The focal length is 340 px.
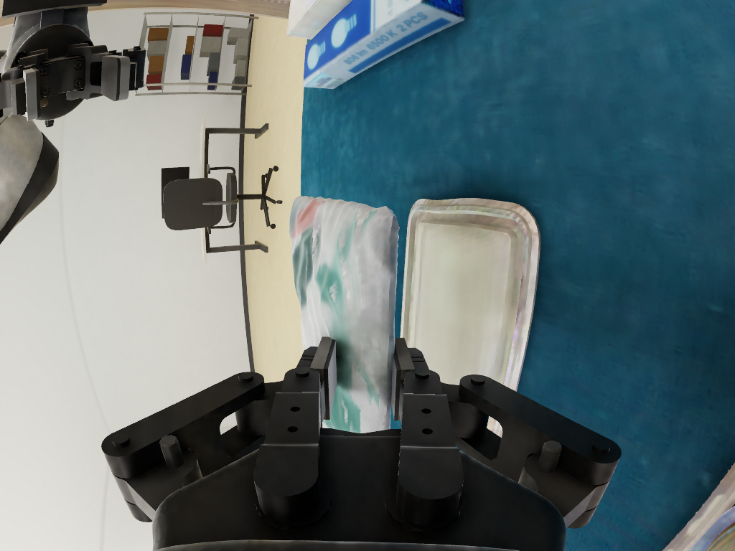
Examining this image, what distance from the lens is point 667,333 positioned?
0.111 metres

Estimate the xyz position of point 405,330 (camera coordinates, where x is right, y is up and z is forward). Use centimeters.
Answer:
(3.3, -4.7, 29.0)

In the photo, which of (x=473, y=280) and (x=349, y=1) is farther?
(x=349, y=1)

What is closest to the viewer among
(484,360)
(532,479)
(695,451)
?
(532,479)

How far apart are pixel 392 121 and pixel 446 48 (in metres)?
0.087

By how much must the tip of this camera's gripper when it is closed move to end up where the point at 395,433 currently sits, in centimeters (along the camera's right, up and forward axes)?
(0.9, -0.2, -6.8)

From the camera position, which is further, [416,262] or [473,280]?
[416,262]

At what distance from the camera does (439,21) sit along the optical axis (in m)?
0.195

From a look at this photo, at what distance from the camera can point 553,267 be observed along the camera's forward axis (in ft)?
0.549

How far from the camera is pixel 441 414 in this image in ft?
0.260

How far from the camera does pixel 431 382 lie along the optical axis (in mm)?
106

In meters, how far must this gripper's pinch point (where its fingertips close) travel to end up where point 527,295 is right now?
0.101

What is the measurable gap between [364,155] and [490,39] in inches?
7.03

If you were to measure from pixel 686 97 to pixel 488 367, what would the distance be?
0.191m

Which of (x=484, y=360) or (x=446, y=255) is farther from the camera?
(x=446, y=255)

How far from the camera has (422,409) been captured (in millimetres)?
82

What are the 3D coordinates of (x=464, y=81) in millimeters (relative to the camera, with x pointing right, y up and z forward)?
(67, 133, 203)

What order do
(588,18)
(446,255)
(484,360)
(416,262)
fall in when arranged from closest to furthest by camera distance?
(588,18)
(484,360)
(446,255)
(416,262)

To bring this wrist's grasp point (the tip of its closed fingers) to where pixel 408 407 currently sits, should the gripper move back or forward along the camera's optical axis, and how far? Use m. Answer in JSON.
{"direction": "back", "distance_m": 0.067}

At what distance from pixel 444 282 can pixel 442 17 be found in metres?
0.191

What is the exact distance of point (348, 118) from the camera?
35.3 centimetres

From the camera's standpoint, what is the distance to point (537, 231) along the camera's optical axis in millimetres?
172

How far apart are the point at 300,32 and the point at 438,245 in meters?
0.290

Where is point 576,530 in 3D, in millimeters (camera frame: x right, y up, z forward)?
(131, -159, 144)

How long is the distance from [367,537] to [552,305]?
16.1 cm

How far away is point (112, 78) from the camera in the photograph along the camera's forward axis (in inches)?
4.52

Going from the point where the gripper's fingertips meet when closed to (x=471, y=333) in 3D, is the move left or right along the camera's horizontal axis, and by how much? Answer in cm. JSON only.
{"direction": "right", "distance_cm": 7.1}
